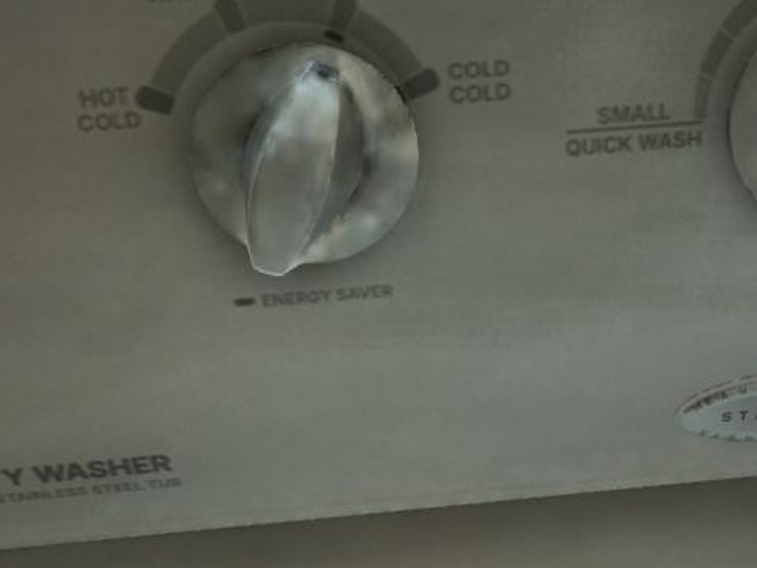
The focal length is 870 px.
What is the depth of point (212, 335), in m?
0.17
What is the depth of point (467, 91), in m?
0.15
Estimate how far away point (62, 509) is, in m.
0.18
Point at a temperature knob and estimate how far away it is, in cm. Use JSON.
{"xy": [338, 142], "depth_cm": 13.4}
